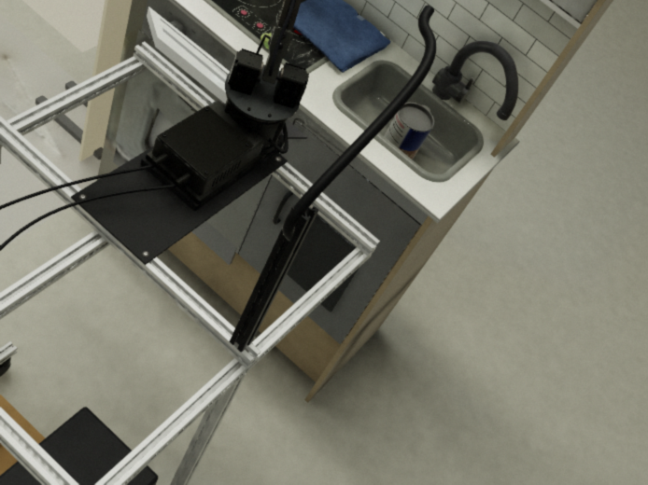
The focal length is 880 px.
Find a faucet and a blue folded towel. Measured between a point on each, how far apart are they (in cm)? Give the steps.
Faucet: at (498, 50), depth ≈ 142.3 cm
Blue folded towel: at (327, 18), depth ≈ 154.9 cm
Difference across the image ≈ 29.2 cm
Depth difference = 154.9 − 142.3 = 12.6 cm
Distance = √(difference across the image² + depth difference²) = √(29.2² + 12.6²) = 31.8 cm
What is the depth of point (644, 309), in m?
2.401
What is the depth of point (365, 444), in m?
1.863
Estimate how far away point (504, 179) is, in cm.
252.3
